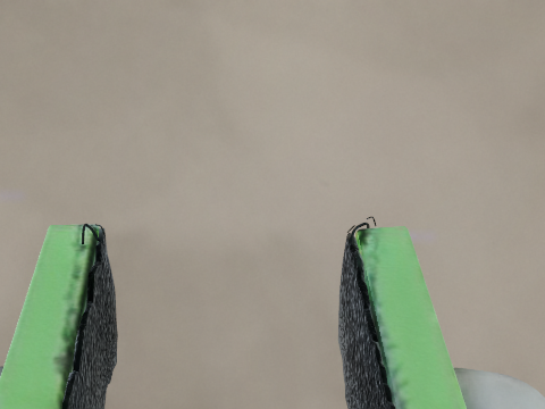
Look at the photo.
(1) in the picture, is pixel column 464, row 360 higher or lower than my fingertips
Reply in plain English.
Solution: In the picture, pixel column 464, row 360 appears lower than the fingertips.
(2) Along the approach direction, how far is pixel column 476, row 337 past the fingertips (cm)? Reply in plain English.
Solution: Around 7.3 centimeters to go.
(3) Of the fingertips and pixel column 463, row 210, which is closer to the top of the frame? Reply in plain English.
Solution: Pixel column 463, row 210 is nearer the top of the frame than the fingertips.
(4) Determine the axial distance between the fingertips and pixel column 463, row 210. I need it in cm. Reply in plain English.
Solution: That'd be 9.7 centimeters.
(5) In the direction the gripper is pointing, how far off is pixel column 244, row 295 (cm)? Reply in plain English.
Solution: 8.1 centimeters more.
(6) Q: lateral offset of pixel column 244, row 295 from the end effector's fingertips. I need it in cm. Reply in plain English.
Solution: 0.6 centimeters to the right, more or less.
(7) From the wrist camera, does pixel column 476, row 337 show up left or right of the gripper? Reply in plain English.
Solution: Right, that's it.
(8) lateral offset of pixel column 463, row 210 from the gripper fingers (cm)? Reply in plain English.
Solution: 7.3 centimeters to the right.
